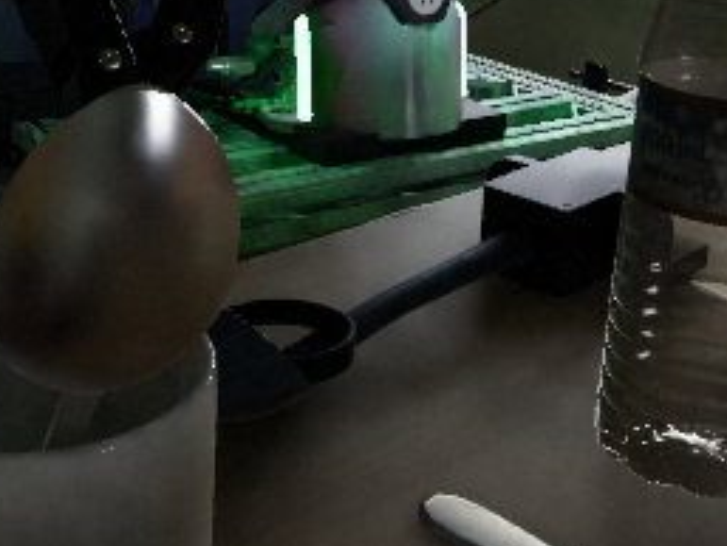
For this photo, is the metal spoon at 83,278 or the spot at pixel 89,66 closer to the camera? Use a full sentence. Comparing the metal spoon at 83,278 and the spot at pixel 89,66, the smaller distance from the camera belongs to the metal spoon at 83,278.
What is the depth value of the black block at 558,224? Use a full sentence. In this image, the depth of the black block at 558,224 is roughly 20.6 inches.
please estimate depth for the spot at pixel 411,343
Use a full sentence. The z-distance from the camera to the spot at pixel 411,343 is 19.2 inches.
